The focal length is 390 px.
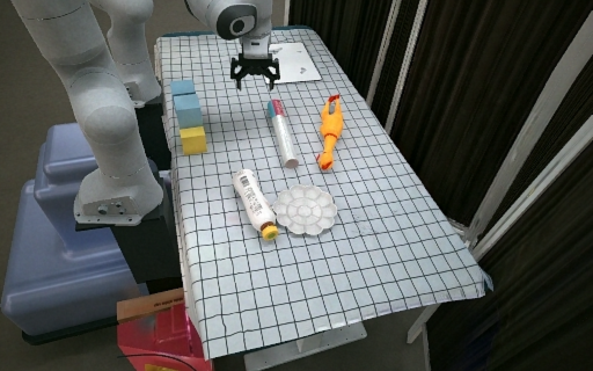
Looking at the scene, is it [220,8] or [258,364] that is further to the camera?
[258,364]

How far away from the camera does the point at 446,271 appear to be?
97.7 centimetres

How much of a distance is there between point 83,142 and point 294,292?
771mm

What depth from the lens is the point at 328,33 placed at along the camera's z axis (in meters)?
1.877

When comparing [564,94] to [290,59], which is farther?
[290,59]

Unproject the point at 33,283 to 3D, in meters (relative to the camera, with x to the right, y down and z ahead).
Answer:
(-0.836, 0.311, 1.224)

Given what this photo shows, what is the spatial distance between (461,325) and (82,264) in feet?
4.019

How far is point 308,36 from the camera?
1747 mm

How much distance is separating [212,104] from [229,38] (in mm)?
441

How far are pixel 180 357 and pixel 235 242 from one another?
17.28 inches

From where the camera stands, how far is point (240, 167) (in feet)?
3.816

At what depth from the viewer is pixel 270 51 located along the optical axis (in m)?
1.620

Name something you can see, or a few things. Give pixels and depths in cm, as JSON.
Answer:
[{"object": "light blue cube", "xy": [190, 118], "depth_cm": 113.7}, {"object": "yellow cube", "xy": [198, 143], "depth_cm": 116.2}, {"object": "white drink bottle", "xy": [249, 197], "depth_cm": 101.5}, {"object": "white paint palette", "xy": [297, 209], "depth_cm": 106.8}, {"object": "rubber chicken", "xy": [335, 128], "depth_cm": 124.1}, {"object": "plastic food wrap roll", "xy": [284, 143], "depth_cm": 118.8}]

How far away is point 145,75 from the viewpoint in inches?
50.64

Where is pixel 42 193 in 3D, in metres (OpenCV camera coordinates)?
(-0.732, 0.022, 1.109)

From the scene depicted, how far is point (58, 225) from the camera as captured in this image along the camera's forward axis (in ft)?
3.961

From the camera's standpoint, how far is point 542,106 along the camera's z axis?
1.221m

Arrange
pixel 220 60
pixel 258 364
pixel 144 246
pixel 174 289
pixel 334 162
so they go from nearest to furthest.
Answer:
1. pixel 144 246
2. pixel 334 162
3. pixel 174 289
4. pixel 258 364
5. pixel 220 60
